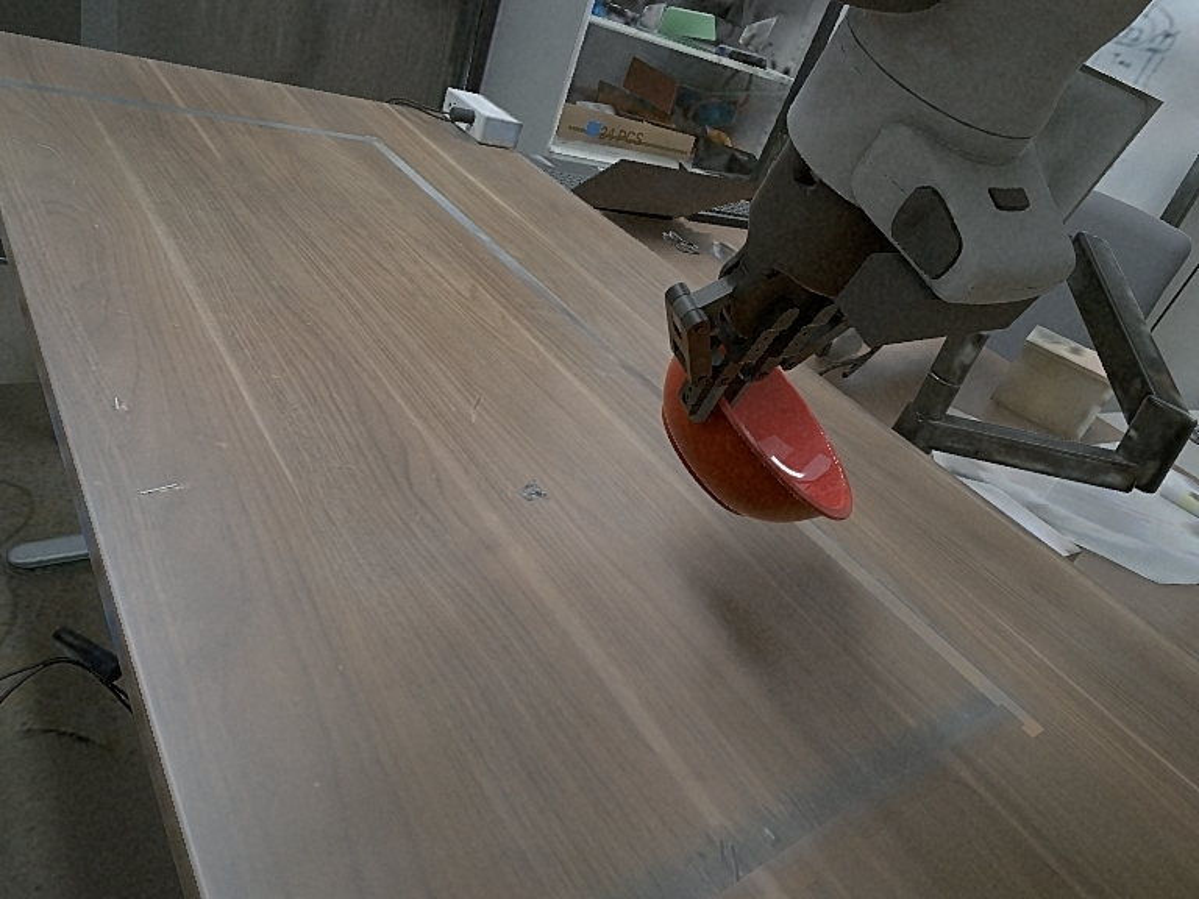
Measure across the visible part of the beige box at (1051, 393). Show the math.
True size ≈ 9.5 cm
Opposite edges: (1037, 422), (1067, 363)
Apparent size = √((1067 − 1037)² + (422 − 363)²) = 66 px
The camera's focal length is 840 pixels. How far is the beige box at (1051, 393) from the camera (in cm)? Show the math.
Depth = focal length × true size / apparent size = 840 × 9.5 / 66 = 120.9 cm
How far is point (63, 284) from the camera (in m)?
0.615
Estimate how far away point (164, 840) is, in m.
1.158
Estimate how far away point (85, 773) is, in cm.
119.9
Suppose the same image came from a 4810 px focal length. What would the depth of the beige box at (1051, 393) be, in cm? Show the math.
Depth = focal length × true size / apparent size = 4810 × 9.5 / 66 = 692.3 cm
